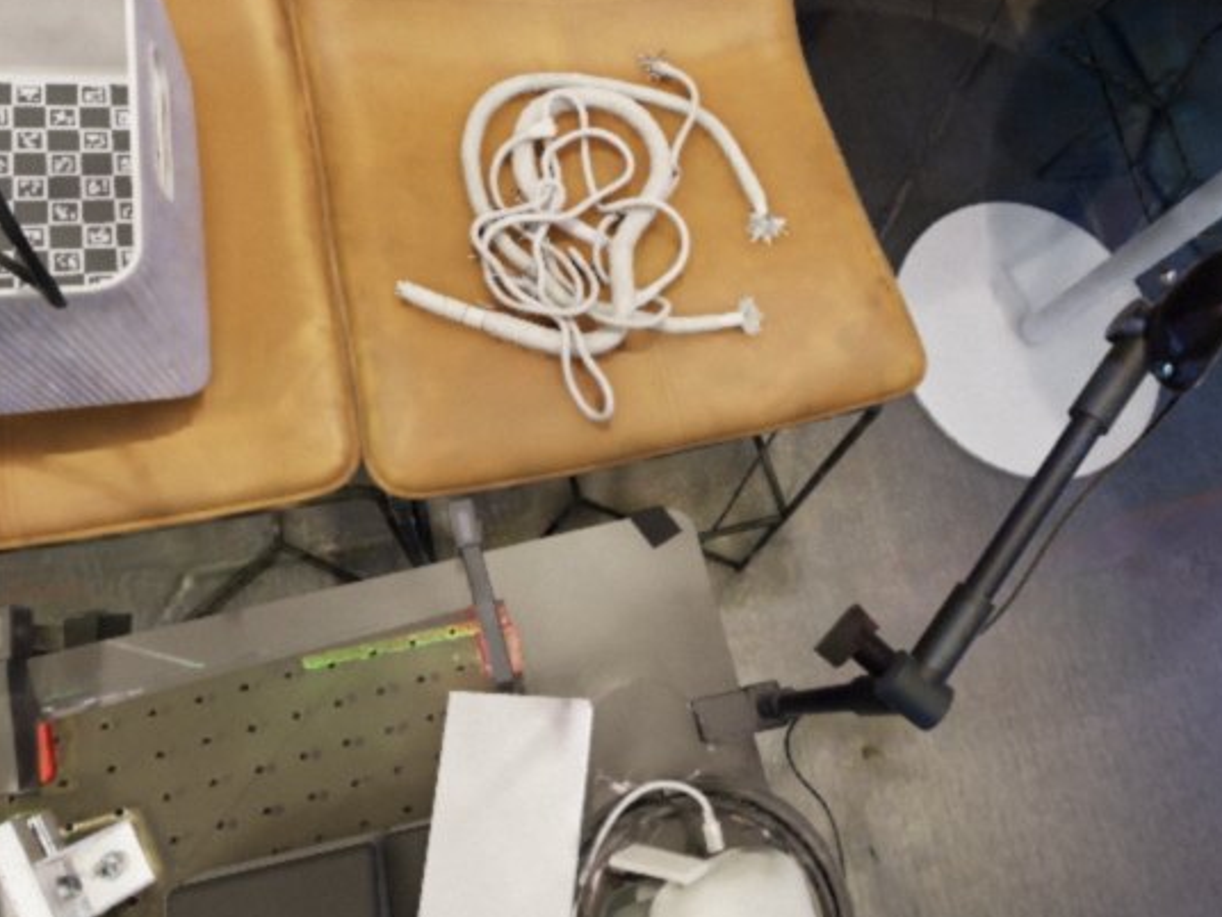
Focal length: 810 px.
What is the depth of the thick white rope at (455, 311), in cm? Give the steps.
Actual size ≈ 12.1 cm
Endpoints: (397, 292), (560, 345)
Size in the image = √((560 − 397)² + (345 − 292)²) = 171 px
Depth = focal length × actual size / size in the image = 810 × 12.1 / 171 = 57.3 cm
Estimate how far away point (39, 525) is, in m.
0.543
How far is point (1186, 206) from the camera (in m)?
1.203
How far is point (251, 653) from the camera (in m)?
0.523
